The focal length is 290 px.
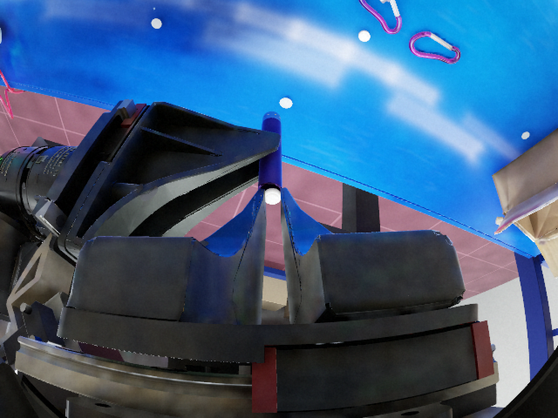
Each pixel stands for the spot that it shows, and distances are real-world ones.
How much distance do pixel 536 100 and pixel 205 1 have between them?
31.7cm

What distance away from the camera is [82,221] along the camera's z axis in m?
0.106

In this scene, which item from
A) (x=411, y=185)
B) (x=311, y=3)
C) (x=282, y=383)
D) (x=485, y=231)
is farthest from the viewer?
(x=485, y=231)

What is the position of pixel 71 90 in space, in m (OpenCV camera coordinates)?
(-0.248, -0.142, 0.260)

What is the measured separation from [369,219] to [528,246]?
33.8cm

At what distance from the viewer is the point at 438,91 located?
8.55 inches

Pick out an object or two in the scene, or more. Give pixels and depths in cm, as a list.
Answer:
- purple carabiner clip [411, 47]: 18.5 cm
- red charging cable [19, 91]: 26.9 cm

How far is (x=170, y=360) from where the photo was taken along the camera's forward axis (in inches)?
2.80

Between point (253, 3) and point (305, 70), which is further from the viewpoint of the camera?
point (305, 70)

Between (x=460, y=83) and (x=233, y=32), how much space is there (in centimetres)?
20.2

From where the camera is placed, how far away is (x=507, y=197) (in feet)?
0.826

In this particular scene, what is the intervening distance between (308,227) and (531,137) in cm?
31.2

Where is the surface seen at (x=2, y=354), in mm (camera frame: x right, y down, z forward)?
(-131, 69, 78)

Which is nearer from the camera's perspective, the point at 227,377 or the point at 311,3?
the point at 227,377

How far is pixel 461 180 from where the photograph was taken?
305mm

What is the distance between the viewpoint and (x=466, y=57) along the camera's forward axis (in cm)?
18.1

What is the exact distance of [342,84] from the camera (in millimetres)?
234

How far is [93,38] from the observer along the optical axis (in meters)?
0.206
